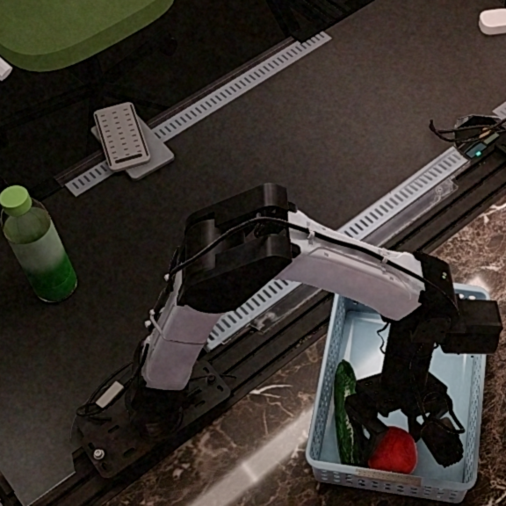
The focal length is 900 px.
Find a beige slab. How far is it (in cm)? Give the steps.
Position in the image: (131, 146)
Edge pixels: (101, 143), (142, 131)
Span in the image = sqrt((142 - 101)^2 + (143 - 131)^2) = 43 px
Real span ≈ 7.0 cm
Distance from the camera = focal length * real span / span in the image = 900 * 7.0 / 43 = 146.5 cm
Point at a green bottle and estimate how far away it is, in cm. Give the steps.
Position in the image: (37, 258)
Edge pixels: (14, 253), (57, 232)
Span in the image = sqrt((57 - 14)^2 + (253 - 232)^2) = 48 px
Real span ≈ 6.3 cm
Distance from the camera = focal length * real span / span in the image = 900 * 6.3 / 48 = 118.1 cm
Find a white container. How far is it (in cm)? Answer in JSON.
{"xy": [502, 18], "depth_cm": 165.2}
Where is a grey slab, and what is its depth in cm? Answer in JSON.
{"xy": [161, 152], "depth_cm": 149.8}
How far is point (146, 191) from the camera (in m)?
1.463
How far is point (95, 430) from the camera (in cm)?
119.4
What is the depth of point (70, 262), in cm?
138.4
